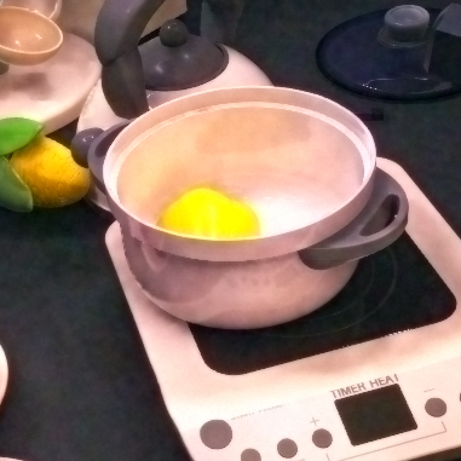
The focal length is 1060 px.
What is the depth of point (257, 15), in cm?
74.7
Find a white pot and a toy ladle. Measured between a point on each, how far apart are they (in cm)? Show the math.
White pot: pixel (247, 131), depth ≈ 50.6 cm
Toy ladle: pixel (38, 38), depth ≈ 67.3 cm
Offset across the image ≈ 14.4 cm
Depth offset = 67.3 − 50.6 = 16.7 cm
Total distance = √(offset across the image² + depth offset²) = √(14.4² + 16.7²) = 22.1 cm
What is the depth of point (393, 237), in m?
0.42
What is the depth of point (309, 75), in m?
0.68
